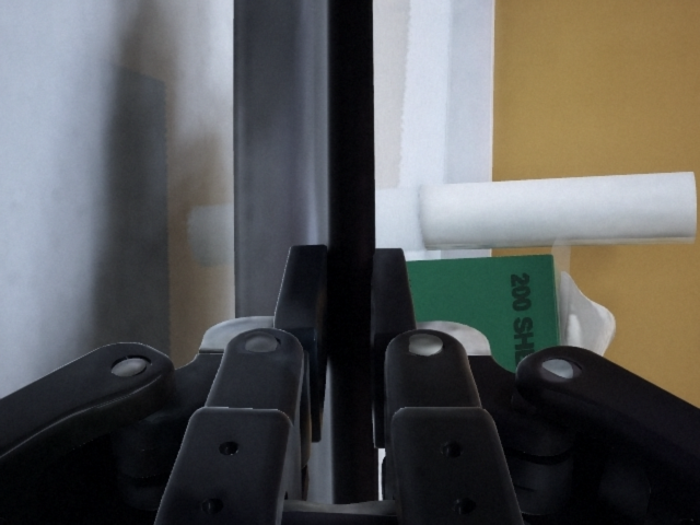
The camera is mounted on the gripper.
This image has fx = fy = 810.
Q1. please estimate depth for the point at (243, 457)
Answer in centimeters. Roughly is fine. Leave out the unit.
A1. 9

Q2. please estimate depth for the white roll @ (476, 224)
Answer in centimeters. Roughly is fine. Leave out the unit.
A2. 66

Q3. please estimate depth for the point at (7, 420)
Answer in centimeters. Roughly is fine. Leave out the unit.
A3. 10

